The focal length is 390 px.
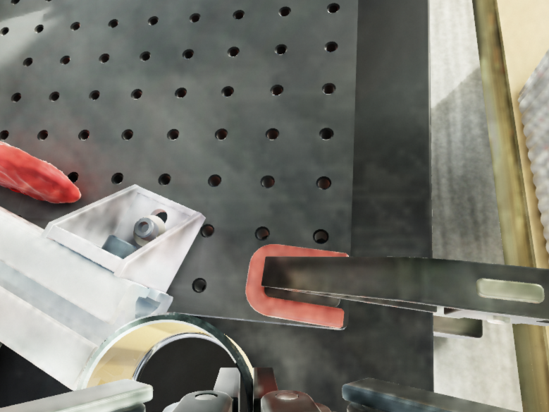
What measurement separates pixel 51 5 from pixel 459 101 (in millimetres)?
1026

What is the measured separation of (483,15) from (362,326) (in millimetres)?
203

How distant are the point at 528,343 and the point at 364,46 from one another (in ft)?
0.539

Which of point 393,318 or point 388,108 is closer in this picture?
point 393,318

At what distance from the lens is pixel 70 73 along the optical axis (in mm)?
221

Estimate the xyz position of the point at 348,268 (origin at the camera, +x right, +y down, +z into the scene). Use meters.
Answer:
(0.026, 0.022, 0.138)

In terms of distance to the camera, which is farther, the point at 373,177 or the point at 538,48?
the point at 538,48

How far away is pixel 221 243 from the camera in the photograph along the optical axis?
0.172 meters

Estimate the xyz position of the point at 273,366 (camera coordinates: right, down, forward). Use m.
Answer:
(0.000, 0.068, 0.163)

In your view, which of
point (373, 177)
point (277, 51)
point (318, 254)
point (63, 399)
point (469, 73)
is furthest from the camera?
point (469, 73)

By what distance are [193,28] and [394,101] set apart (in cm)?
11.6

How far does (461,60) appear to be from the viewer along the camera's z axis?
3.591ft

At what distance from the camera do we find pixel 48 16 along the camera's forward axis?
240mm

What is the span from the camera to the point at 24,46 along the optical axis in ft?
0.767

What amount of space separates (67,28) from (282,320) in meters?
0.215

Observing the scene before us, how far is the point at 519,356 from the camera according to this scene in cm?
18.8

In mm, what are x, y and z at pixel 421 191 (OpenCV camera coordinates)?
(66, -6, 182)

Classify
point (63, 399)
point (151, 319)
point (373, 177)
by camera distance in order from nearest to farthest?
1. point (63, 399)
2. point (151, 319)
3. point (373, 177)

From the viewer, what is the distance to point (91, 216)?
157 mm

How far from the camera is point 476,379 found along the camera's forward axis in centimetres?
82.2

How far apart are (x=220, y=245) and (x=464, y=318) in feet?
0.401

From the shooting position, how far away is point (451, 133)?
3.357 feet
